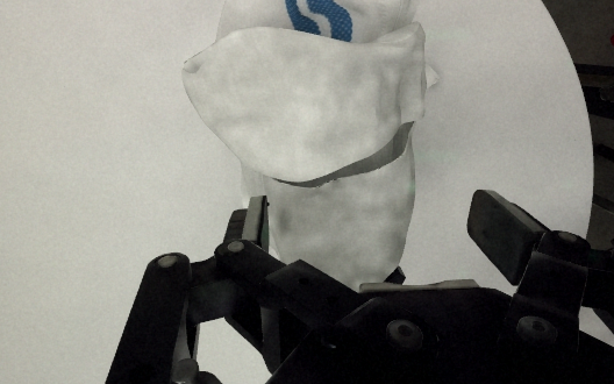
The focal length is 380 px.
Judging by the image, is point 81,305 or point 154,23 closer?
point 154,23

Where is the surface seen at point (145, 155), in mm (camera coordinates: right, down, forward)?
(-183, -42, 431)

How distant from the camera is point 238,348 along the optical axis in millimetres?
551

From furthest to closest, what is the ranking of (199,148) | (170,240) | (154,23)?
(170,240)
(199,148)
(154,23)

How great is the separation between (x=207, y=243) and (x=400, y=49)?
394 mm

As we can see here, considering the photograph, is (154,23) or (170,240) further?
(170,240)

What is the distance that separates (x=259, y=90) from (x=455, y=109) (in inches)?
13.47

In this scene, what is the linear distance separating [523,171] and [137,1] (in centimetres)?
46.5

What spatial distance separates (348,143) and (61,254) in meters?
0.466

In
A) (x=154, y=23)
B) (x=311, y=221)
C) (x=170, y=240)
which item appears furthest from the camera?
(x=170, y=240)

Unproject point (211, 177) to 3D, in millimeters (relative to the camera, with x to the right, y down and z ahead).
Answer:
(-113, -17, 446)

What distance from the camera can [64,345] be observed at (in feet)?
1.744

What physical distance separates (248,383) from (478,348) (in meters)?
0.576

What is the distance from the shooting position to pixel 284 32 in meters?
0.140

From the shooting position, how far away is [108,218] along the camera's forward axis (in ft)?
1.507

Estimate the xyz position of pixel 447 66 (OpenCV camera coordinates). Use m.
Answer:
(0.150, -0.134, 0.412)

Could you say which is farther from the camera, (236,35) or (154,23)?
(154,23)

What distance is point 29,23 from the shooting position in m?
0.373

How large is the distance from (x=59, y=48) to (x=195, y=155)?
0.169 m

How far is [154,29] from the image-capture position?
15.02 inches

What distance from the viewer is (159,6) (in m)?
0.374

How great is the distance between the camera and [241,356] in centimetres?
55.7

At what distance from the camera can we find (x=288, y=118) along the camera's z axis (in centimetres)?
14.7
